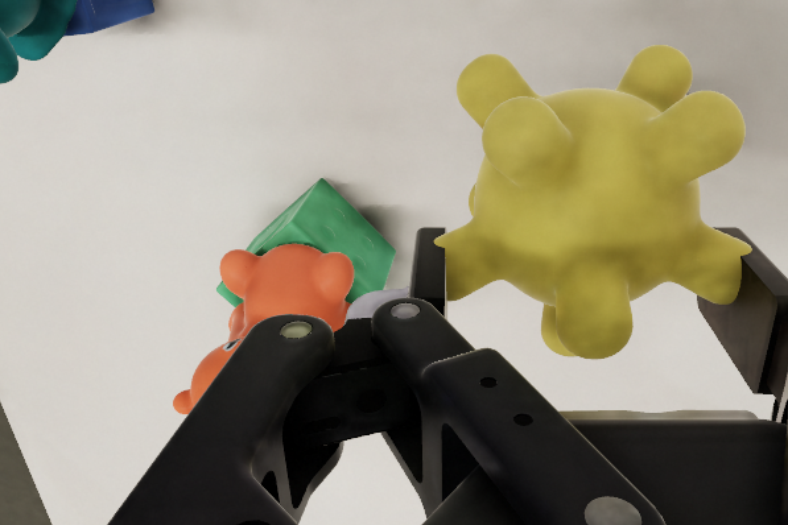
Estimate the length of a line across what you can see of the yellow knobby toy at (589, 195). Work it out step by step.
Actual size ≈ 5.5 cm
Edge pixels: (584, 88), (599, 358)
Size in the image = √((599 − 584)² + (358 − 88)²) = 270 px
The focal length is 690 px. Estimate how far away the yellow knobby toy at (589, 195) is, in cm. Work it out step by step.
Depth = focal length × actual size ÷ size in the image = 690 × 5.5 ÷ 270 = 14.1 cm
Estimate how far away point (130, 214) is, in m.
0.362
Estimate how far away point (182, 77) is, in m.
0.323
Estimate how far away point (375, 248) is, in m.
0.341
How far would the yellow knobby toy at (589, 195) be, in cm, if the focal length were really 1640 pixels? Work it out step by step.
Depth = focal length × actual size ÷ size in the image = 1640 × 5.5 ÷ 270 = 33.4 cm
